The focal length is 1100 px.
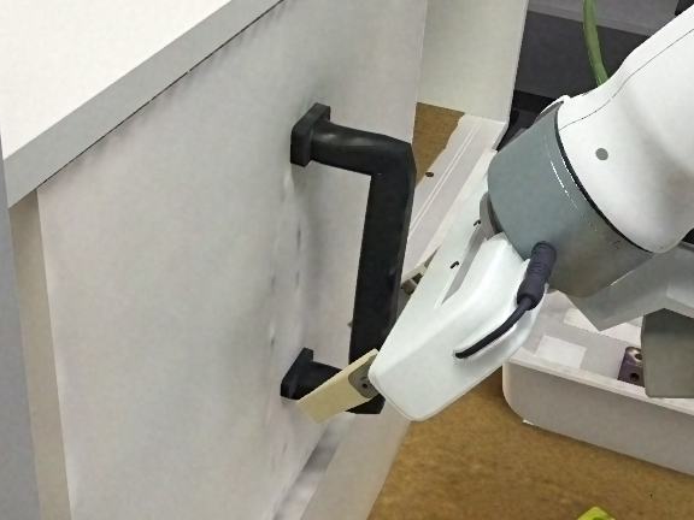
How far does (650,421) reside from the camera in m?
1.134

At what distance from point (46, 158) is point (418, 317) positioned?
0.229m

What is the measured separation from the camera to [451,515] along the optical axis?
3.558ft

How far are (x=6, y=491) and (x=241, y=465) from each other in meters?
0.339

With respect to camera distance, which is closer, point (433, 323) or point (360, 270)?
point (433, 323)

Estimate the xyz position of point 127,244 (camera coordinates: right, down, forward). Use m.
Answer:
(-0.087, -0.006, 0.437)

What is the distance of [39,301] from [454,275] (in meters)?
0.231

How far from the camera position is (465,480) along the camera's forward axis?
112.6cm

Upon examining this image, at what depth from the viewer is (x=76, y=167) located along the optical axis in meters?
0.386

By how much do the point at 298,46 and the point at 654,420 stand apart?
716 mm

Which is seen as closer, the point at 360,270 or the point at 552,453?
the point at 360,270

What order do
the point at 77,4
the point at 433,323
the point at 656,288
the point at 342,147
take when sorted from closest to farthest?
1. the point at 77,4
2. the point at 433,323
3. the point at 656,288
4. the point at 342,147

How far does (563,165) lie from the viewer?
1.658 ft

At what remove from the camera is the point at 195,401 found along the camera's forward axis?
55.0 centimetres

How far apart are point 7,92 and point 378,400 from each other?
14.41 inches

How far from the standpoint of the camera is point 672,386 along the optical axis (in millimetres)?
579

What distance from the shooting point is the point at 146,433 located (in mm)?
501

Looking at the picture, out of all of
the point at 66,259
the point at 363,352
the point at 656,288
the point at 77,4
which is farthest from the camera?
the point at 363,352

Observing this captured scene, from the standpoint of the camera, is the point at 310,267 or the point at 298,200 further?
the point at 310,267

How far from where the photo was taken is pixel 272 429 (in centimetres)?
68.9

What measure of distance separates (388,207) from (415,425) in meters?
0.623

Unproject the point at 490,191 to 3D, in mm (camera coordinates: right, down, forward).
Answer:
(70, -33, 536)

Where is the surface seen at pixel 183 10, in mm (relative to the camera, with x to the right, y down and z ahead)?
(-67, -103, 456)
